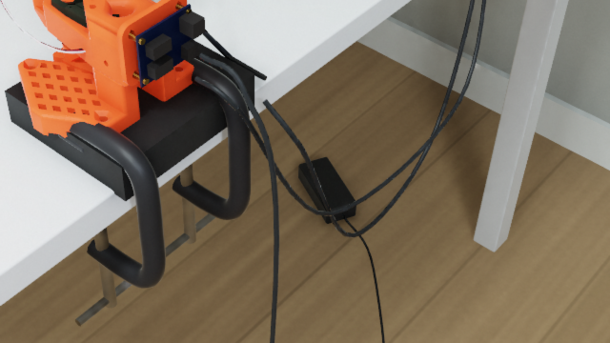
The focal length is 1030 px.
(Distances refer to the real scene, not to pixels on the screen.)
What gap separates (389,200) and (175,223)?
342 mm

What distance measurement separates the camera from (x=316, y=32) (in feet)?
2.42

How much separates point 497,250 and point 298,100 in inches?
18.13

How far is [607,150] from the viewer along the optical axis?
67.21 inches

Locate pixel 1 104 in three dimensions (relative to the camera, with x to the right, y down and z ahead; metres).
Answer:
(-0.197, -0.044, 0.670)

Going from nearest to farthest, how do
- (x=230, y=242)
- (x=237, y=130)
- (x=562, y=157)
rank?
1. (x=237, y=130)
2. (x=230, y=242)
3. (x=562, y=157)

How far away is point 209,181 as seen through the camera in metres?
1.67

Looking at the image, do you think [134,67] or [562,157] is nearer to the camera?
[134,67]

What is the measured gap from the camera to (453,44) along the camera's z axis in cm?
182.0

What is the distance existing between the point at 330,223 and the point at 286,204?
0.08 m

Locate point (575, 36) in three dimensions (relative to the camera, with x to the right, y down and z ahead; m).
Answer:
(0.430, -0.215, 1.642)

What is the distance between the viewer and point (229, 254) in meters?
1.56

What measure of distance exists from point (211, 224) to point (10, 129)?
3.149 feet

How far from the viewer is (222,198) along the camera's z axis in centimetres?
72.2

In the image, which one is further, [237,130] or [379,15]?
[379,15]

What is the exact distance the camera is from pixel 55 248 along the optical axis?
59.7cm

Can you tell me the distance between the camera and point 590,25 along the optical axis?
1.61 m
